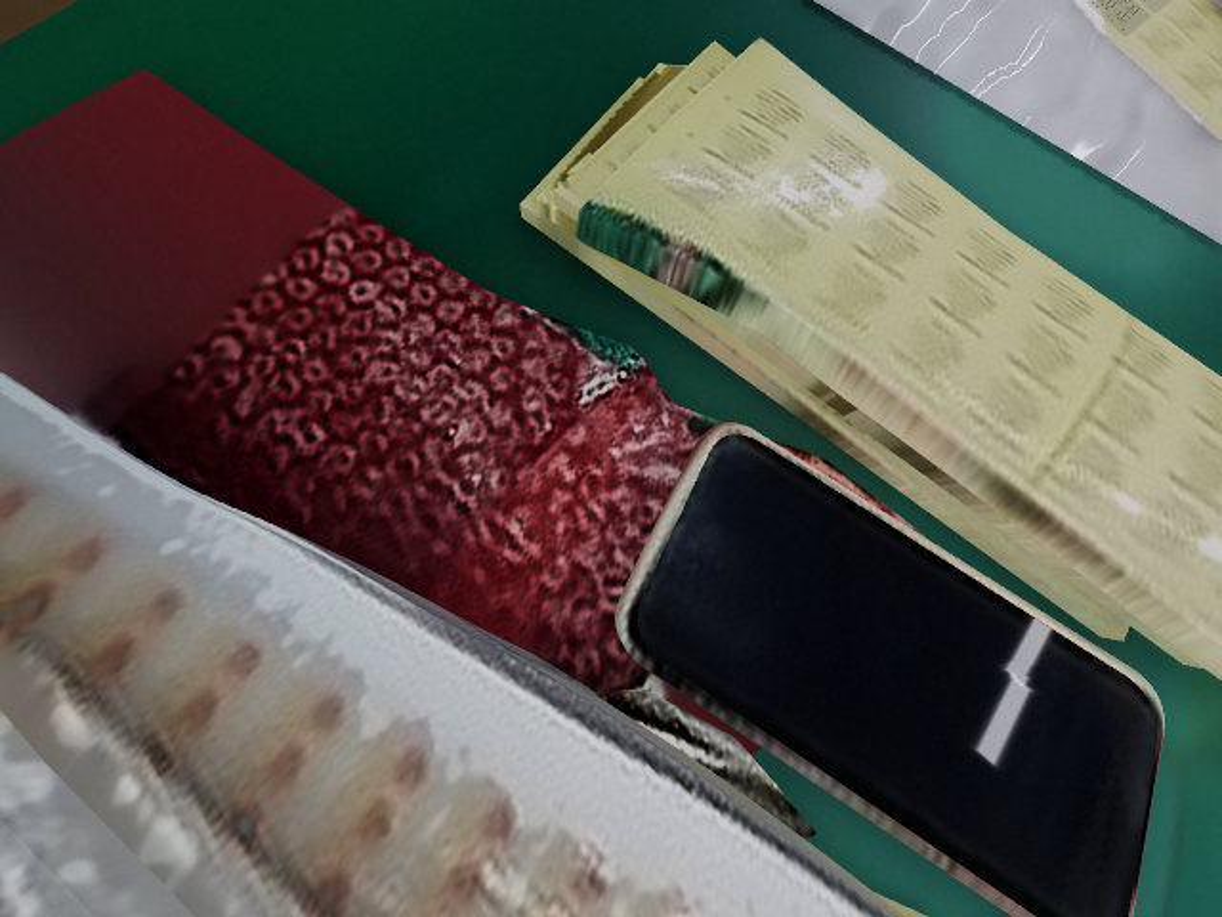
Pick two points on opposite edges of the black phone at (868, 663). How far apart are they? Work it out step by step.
True size ≈ 16.7 cm
Edges: (653, 528), (1145, 838)
Apparent size = √((1145 - 653)² + (838 - 528)²) = 582 px
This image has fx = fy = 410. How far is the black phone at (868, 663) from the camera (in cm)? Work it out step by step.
Distance from the camera = focal length × true size / apparent size = 410 × 16.7 / 582 = 11.8 cm
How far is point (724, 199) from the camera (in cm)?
12.8
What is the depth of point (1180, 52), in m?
0.20
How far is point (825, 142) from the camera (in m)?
0.14
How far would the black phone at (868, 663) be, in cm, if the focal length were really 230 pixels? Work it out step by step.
Distance from the camera = focal length × true size / apparent size = 230 × 16.7 / 582 = 6.6 cm
